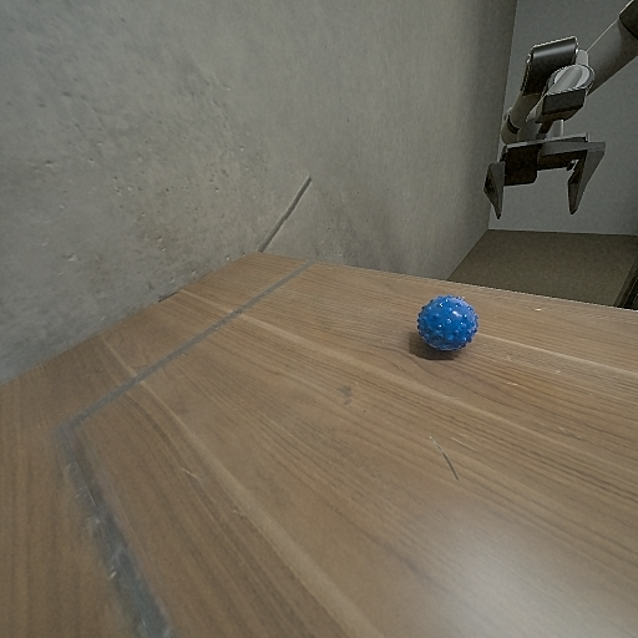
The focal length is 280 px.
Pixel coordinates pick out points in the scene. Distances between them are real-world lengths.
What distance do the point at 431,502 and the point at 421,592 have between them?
0.051 m

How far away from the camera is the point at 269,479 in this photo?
9.32 inches

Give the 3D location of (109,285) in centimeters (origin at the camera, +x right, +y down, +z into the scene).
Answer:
(-39.8, -6.3, 52.4)

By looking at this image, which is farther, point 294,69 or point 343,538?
point 294,69

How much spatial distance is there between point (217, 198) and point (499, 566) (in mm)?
725

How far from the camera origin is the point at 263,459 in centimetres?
25.3

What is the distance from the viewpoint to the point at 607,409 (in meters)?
0.229

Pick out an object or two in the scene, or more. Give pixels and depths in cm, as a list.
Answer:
- blue ball [446, 327]: 28.2 cm

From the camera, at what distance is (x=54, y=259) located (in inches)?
18.11

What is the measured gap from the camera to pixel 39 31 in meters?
0.395

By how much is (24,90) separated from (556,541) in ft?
2.524

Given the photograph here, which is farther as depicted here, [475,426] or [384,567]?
[475,426]

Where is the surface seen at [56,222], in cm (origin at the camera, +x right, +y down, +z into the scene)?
(-42.9, -15.8, 45.2)

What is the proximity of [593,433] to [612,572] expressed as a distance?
9.5cm

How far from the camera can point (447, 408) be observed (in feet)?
0.846

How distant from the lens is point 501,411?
245mm

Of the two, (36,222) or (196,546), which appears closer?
(196,546)

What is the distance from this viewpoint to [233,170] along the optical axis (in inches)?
25.73
